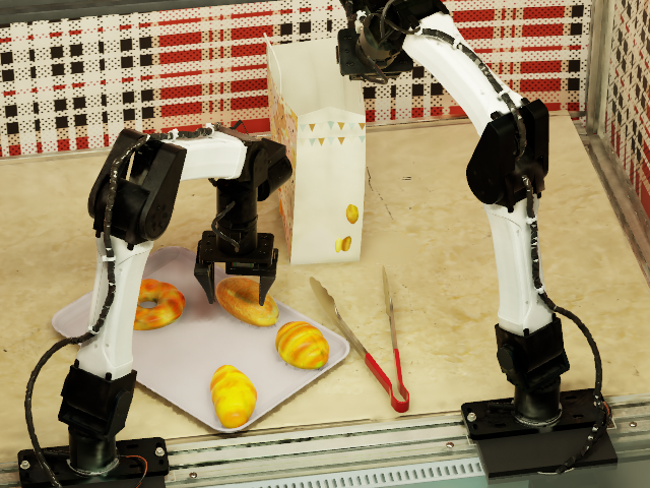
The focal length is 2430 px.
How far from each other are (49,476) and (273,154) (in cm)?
55.5

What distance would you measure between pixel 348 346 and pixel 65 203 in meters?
0.57

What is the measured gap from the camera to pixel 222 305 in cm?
355.8

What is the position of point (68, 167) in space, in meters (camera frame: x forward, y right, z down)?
(3.872, -0.408, -0.122)

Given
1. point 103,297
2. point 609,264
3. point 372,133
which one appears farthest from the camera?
point 372,133

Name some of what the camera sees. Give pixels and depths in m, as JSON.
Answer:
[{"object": "oval bread", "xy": [232, 300], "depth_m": 3.538}, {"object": "white paper bag", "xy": [317, 219], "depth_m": 3.624}, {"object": "yellow bread", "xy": [235, 398], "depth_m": 3.361}]

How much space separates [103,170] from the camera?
3135 mm

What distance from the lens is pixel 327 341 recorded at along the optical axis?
11.528ft

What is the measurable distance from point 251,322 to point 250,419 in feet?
0.67

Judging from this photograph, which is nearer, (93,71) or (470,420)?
(470,420)

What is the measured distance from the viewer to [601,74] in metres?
3.99

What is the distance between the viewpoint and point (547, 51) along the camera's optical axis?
399.0 cm

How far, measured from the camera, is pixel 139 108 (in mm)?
3939

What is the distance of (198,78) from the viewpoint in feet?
12.89

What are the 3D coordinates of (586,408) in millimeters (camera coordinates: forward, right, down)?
(3367, 362, 227)

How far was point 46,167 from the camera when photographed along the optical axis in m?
3.87

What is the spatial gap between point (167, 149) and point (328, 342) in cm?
51.9

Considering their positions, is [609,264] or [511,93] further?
[609,264]
